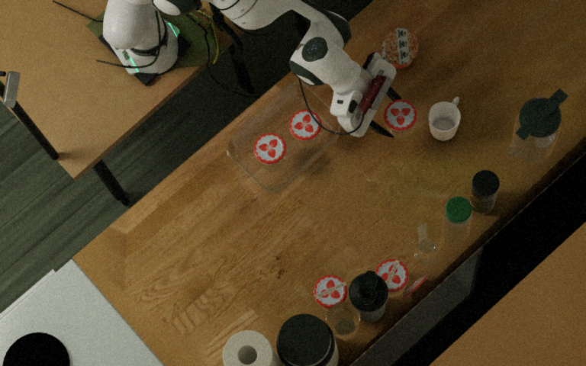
The camera depth at the spot at (56, 66) is 3.54 metres.
The straight-line distance between the spot at (542, 252) and the spot at (449, 143) is 0.95 metres.
Looking through the camera, the spot at (266, 155) is about 3.14 metres away.
